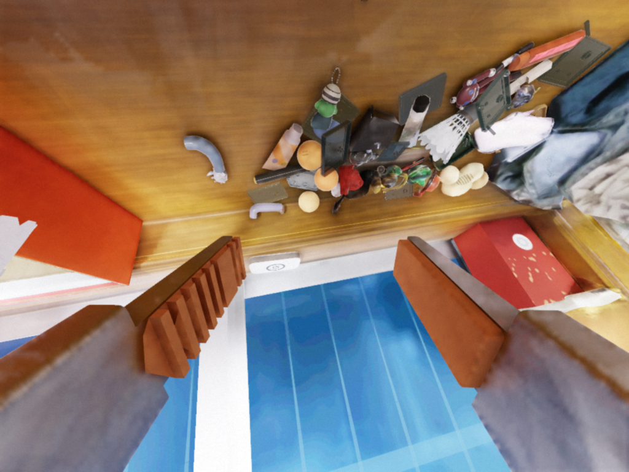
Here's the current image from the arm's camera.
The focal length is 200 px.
Question: How far away does the spot at (35, 399) sit from the point where this was shot?
Answer: 0.021 m

Question: what depth is the red box @ (494, 258) at
Answer: 0.405 m

Question: Determine whether the orange ball @ (313, 153) or the flat rectangular slab @ (280, 193) is closer to the camera.
Answer: the orange ball

